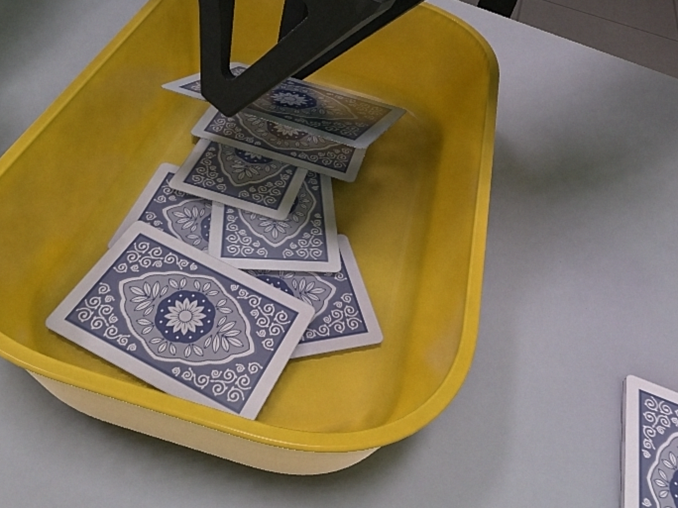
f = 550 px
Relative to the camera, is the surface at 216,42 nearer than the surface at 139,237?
Yes
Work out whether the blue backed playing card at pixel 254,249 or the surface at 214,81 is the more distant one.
blue backed playing card at pixel 254,249
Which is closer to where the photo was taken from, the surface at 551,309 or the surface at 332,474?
surface at 332,474
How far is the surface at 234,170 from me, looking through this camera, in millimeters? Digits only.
267
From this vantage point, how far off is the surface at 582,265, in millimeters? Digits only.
280
